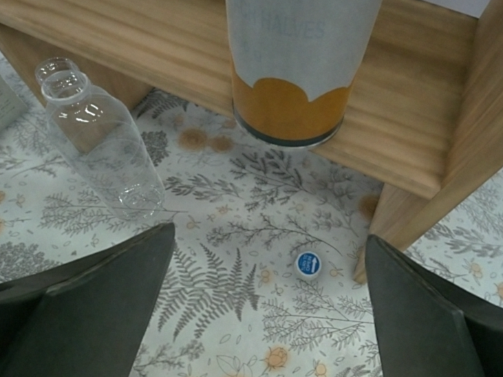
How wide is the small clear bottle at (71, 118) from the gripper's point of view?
Just about 6.5 centimeters.
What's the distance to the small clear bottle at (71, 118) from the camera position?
I'd say 24.9 centimeters.
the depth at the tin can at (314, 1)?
Estimated at 12.4 centimeters.
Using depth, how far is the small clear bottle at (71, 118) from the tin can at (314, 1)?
That's roughly 21.4 centimeters.
